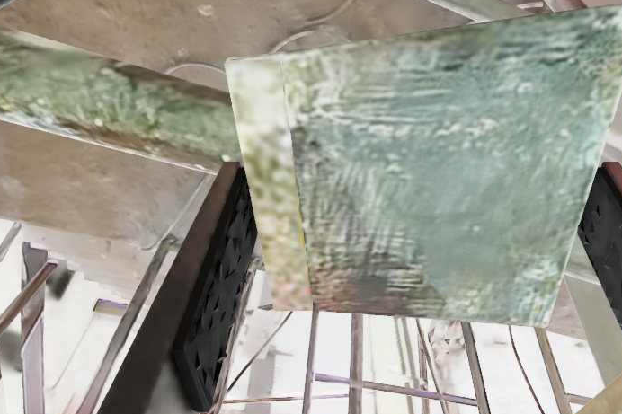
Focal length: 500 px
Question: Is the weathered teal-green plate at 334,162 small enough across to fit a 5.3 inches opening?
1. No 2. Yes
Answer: 2

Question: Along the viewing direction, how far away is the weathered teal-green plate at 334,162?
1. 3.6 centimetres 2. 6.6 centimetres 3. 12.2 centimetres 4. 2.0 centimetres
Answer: 3

